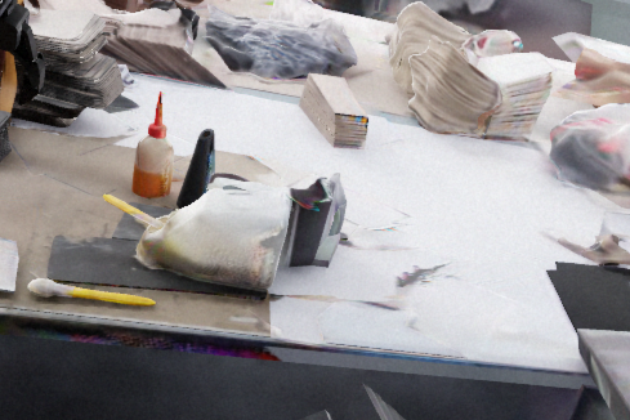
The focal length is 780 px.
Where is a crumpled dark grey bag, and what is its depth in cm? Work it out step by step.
Pixel: (313, 50)
Edges: (203, 37), (356, 53)
Size in pixels = sqrt((356 - 203)^2 + (53 - 37)^2) = 154 px
Real size: about 40.0 cm
Distance = focal length * real size / size in pixels = 780 * 40.0 / 154 = 202.6 cm
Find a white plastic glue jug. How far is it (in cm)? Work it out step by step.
Pixel: (255, 220)
Edges: (205, 278), (220, 189)
Size in pixels = sqrt((220 - 205)^2 + (278 - 189)^2) = 90 px
Real size: about 12.4 cm
Distance = focal length * real size / size in pixels = 780 * 12.4 / 90 = 107.5 cm
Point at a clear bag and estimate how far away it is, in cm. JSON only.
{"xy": [589, 141], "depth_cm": 171.5}
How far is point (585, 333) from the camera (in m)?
1.126
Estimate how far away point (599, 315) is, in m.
1.276
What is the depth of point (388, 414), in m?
0.922
